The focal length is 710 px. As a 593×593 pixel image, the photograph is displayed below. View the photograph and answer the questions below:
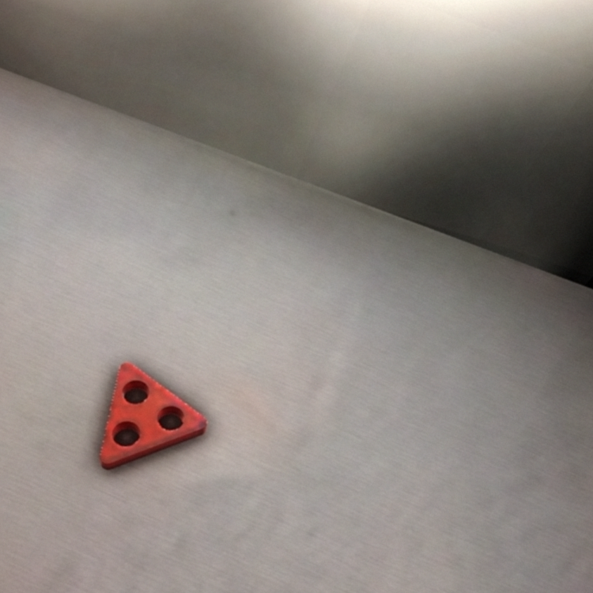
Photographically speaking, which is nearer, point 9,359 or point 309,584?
point 309,584

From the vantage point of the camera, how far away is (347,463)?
363 mm

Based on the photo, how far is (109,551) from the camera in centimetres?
32.0

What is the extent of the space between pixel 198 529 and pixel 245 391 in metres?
0.075

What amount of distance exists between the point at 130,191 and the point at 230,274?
3.26 inches

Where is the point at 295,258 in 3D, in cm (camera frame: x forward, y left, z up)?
(42.9, 0.0, 2.3)

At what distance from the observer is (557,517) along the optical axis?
0.367 m

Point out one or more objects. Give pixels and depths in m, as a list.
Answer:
- red triangle block [195, 425]: 0.350 m

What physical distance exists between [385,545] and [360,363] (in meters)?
0.099

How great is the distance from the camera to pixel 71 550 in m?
0.318

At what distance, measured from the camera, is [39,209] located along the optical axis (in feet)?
1.361

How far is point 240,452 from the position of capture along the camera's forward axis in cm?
35.6

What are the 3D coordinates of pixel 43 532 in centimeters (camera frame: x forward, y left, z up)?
(32.0, 11.3, -10.5)

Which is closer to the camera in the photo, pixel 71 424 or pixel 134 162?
pixel 71 424

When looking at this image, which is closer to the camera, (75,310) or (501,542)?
(501,542)

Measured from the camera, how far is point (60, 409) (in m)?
0.352

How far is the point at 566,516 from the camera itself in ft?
1.207

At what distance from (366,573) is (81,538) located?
0.433ft
